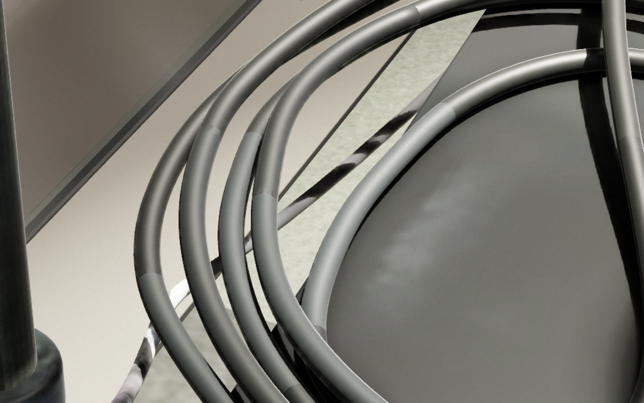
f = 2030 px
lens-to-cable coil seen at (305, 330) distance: 420 mm
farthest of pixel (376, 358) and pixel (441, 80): pixel (441, 80)
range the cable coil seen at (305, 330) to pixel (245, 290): 26 mm
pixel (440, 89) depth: 513 mm
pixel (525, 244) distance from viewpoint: 464 mm
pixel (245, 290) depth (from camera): 442 mm
